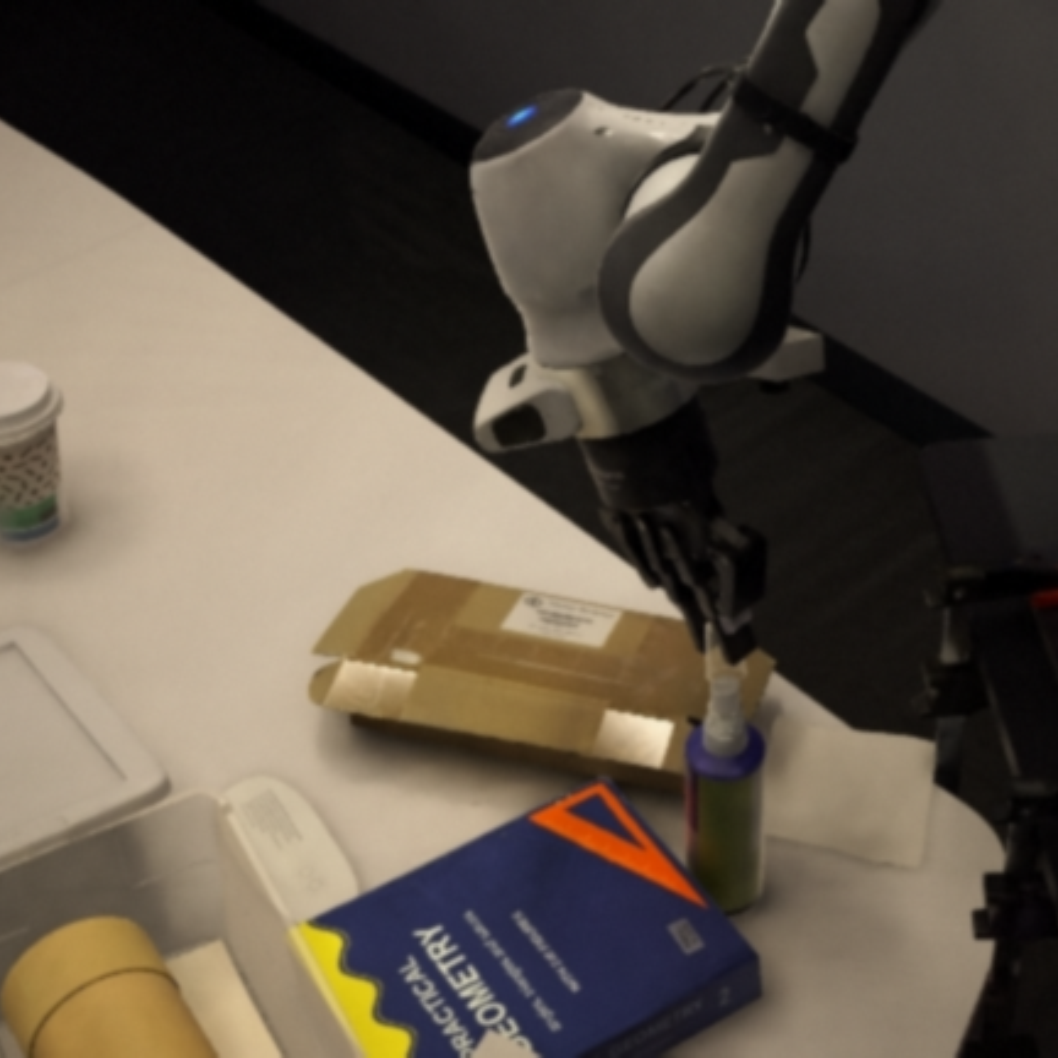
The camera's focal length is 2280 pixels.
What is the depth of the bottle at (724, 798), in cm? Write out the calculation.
Actual size ≈ 4.9 cm
Endpoints: (686, 798), (764, 798)
Size in pixels = 764 - 686 = 78 px
Depth = focal length × actual size / size in pixels = 2280 × 4.9 / 78 = 143.2 cm
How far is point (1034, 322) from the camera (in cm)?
278.4
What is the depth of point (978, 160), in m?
2.724
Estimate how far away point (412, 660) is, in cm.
158.4
